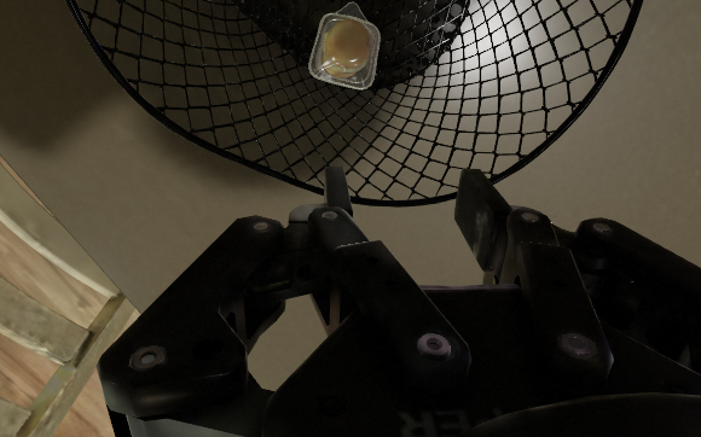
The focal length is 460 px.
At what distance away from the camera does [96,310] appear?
152.6cm

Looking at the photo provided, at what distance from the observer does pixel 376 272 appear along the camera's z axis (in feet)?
0.319

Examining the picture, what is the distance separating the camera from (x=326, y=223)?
0.401ft

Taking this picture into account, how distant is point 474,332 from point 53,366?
6.387ft

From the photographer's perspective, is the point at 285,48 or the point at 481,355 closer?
the point at 481,355

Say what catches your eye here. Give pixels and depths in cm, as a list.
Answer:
- packaged snack [341, 34]: 23.6 cm
- black mesh basket [203, 144]: 18.3 cm

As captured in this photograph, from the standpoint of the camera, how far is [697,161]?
0.322 meters

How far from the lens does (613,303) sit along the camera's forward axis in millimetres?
133

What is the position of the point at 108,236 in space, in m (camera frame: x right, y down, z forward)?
(-0.168, 0.012, 0.323)

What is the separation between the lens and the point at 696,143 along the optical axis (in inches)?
12.37

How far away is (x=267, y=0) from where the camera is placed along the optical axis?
0.819ft

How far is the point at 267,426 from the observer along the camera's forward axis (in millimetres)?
73

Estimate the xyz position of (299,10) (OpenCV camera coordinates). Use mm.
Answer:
(-28, -116, 256)

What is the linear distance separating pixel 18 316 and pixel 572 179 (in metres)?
0.541

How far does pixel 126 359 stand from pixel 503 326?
0.233 ft

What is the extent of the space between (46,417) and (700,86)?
1.976ft

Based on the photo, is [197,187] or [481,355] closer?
[481,355]

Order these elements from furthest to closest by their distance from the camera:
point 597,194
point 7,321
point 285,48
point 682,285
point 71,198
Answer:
point 7,321
point 597,194
point 71,198
point 285,48
point 682,285
